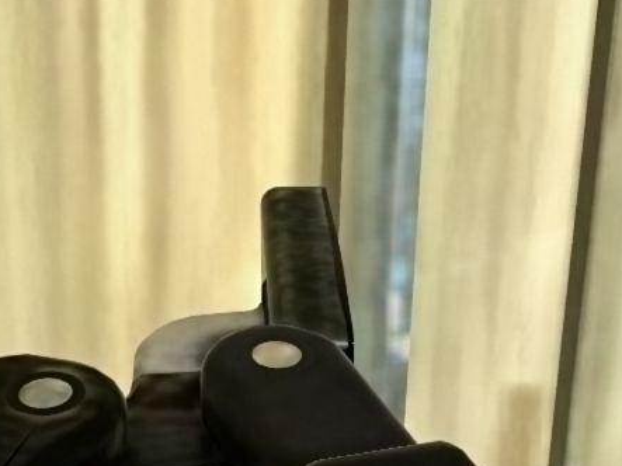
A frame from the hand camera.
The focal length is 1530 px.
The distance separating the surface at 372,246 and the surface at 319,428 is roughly 121 mm.
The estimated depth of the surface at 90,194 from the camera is 254 mm.
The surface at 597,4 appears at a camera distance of 259 mm.
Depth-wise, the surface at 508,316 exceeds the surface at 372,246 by 48 mm.
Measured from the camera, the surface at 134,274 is 262 mm away.
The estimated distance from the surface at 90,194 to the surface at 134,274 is 17 mm.
